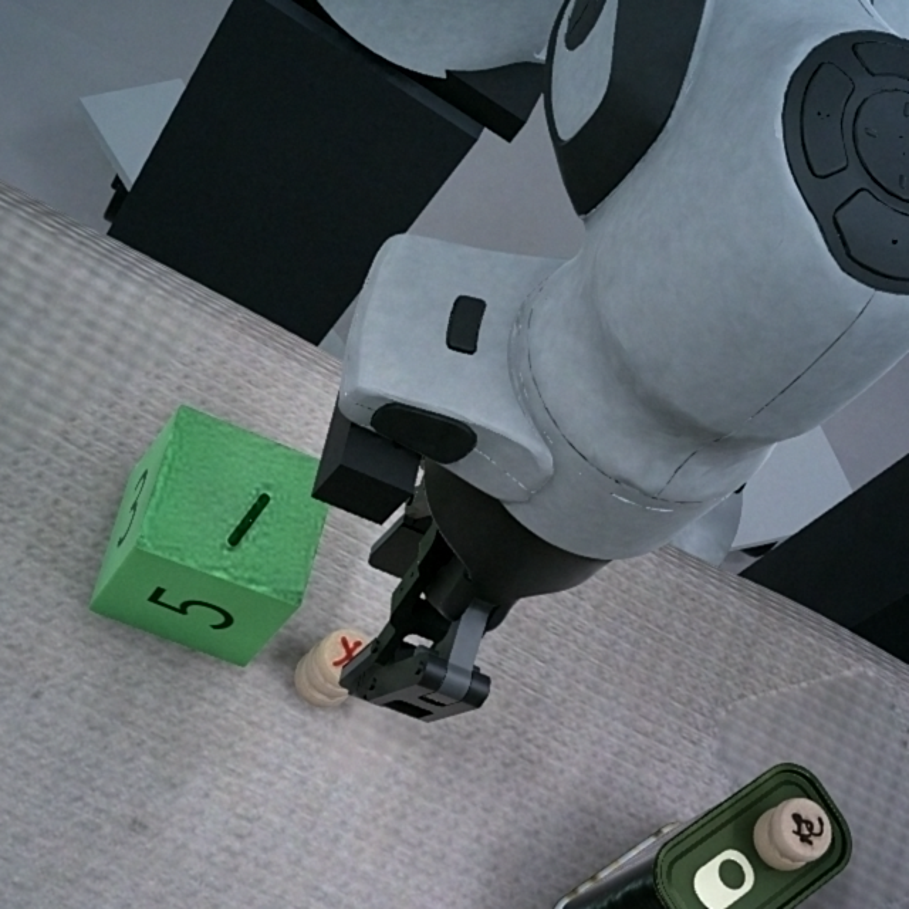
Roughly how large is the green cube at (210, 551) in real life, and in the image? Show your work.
Actual span: about 9.3 cm
Edges: (177, 643), (255, 433)
Span in pixels = sqrt((255 - 177)^2 + (643 - 433)^2) = 224 px
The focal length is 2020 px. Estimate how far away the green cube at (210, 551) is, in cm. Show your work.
Distance = focal length * actual span / span in pixels = 2020 * 9.3 / 224 = 83.9 cm
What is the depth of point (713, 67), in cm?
55.7
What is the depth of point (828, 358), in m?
0.536
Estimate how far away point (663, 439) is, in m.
0.585
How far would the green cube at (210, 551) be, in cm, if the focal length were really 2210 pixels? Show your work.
Distance = focal length * actual span / span in pixels = 2210 * 9.3 / 224 = 91.8 cm
